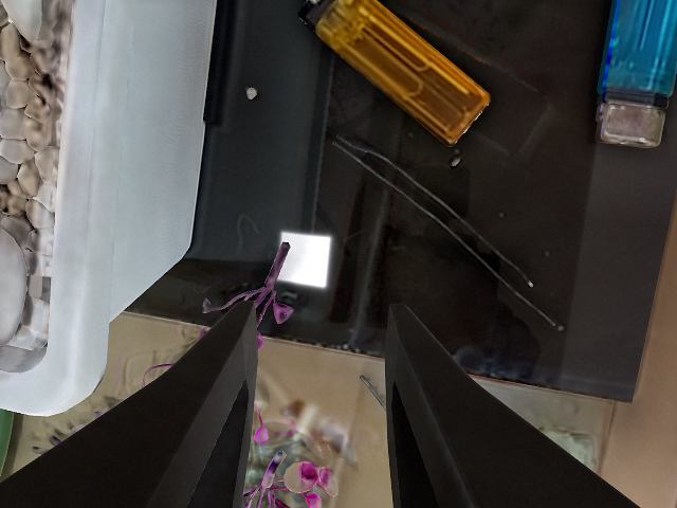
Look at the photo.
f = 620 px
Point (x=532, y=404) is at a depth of 25.0 centimeters.
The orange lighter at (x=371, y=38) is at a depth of 23.3 centimeters.
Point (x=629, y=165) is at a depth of 23.4 centimeters.
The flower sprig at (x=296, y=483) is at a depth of 23.3 centimeters.
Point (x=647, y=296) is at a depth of 23.7 centimeters.
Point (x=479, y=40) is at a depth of 23.8 centimeters.
